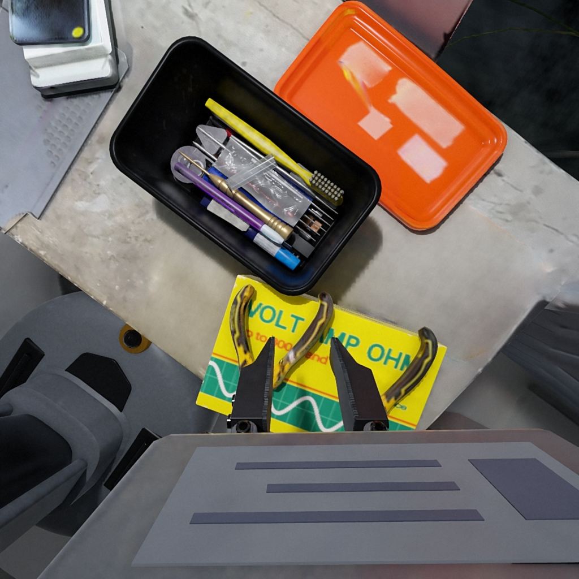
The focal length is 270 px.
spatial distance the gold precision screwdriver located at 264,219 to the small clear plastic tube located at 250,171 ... 4.0 centimetres.
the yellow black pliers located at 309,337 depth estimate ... 21.0 centimetres.
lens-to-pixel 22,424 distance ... 47.8 centimetres.
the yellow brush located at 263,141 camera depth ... 23.6 centimetres.
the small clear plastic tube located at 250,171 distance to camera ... 21.6 centimetres.
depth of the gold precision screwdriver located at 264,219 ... 23.6 centimetres.
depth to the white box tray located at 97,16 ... 24.1 centimetres.
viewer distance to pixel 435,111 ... 24.7 centimetres.
